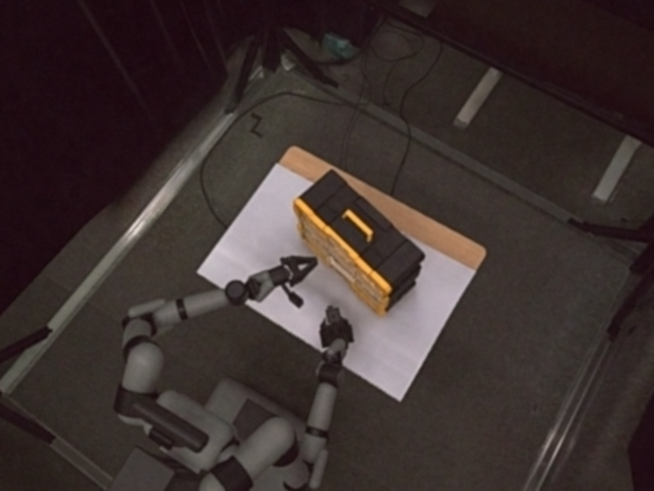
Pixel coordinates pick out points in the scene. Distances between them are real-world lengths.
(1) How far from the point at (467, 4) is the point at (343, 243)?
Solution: Approx. 1.23 m.
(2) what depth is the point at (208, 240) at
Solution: Approx. 2.82 m.
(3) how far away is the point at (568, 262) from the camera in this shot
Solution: Approx. 2.71 m.
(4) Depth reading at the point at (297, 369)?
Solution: Approx. 2.59 m.
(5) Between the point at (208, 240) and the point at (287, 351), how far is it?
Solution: Approx. 0.64 m.
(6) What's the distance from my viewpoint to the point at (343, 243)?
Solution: Approx. 1.75 m.
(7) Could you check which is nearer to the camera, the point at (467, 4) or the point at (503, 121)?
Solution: The point at (467, 4).
